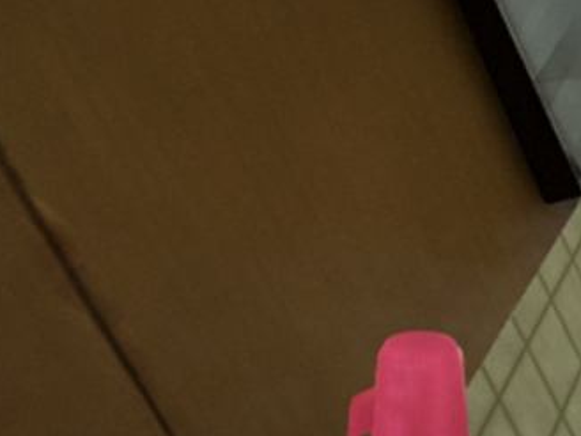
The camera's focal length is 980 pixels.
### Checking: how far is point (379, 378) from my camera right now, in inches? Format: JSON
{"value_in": 5}

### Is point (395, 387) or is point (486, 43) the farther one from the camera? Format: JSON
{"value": "point (486, 43)"}

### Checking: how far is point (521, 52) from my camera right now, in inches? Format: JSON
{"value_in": 23}

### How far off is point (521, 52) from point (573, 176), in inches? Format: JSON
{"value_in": 4}

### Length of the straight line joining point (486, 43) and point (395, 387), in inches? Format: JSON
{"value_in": 21}

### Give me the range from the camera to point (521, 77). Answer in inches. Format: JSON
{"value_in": 25}

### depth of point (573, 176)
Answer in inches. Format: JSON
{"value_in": 25}

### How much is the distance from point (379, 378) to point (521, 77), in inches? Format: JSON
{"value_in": 21}

